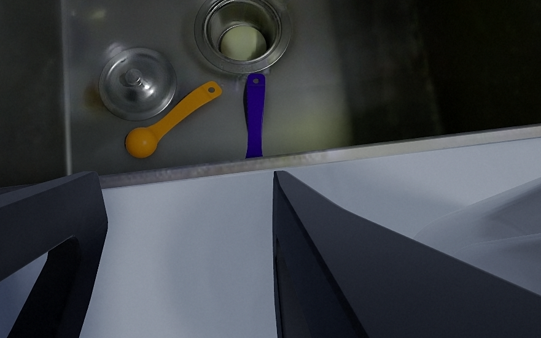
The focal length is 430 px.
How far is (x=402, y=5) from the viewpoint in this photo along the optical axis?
1.510 feet

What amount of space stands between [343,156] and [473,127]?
0.718ft

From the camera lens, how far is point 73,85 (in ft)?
1.396

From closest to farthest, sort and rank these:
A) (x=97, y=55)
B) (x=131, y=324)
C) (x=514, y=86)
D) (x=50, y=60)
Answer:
(x=131, y=324)
(x=514, y=86)
(x=50, y=60)
(x=97, y=55)

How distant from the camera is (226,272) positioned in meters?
0.187

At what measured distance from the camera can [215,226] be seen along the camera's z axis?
191mm

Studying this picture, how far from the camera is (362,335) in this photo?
0.084 ft

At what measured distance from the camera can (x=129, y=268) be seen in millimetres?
186

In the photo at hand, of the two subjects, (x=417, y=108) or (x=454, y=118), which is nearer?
(x=454, y=118)

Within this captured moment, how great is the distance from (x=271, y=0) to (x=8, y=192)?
431 millimetres

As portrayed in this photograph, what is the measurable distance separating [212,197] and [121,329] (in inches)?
2.67

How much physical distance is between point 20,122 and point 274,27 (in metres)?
0.259

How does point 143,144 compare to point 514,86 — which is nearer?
point 514,86

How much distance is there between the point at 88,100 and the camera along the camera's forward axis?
0.423m

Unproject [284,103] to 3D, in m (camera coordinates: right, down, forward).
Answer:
(0.013, -0.065, 0.431)

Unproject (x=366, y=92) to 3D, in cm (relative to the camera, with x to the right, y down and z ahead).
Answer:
(9.6, -7.6, 43.7)

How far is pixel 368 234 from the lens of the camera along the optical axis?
45mm

